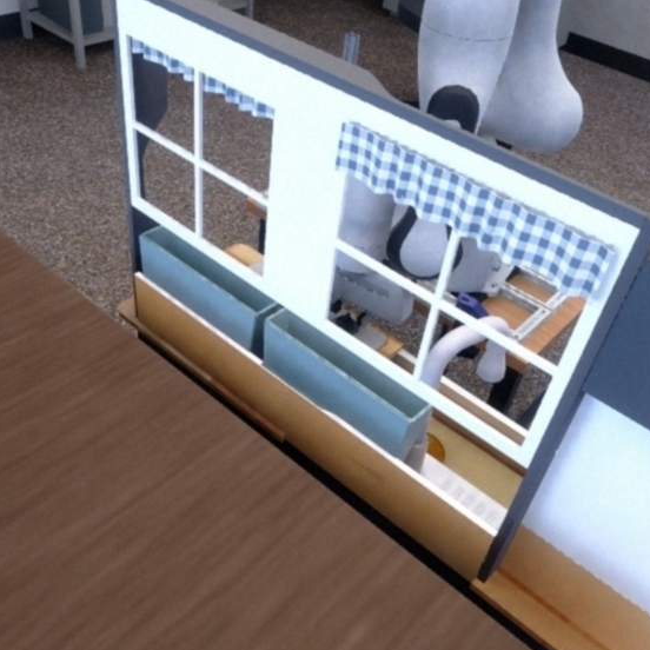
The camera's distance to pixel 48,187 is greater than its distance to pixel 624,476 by 1.69 m.
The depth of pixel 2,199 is 2.34 m.
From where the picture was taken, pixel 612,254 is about 0.58 m away.
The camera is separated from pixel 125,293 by 2.05 m.
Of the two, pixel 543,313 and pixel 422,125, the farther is pixel 543,313.
